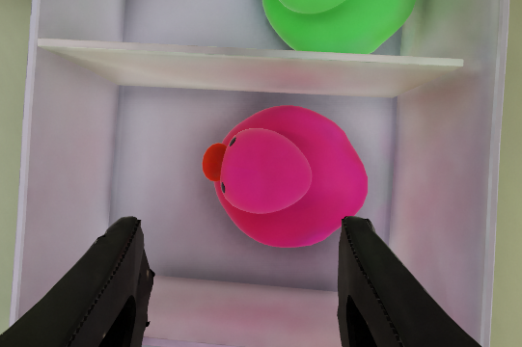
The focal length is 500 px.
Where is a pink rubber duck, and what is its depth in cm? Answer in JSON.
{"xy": [265, 182], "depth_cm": 13.9}
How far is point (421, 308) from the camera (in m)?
0.07
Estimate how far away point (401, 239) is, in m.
0.17
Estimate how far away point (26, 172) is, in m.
0.12
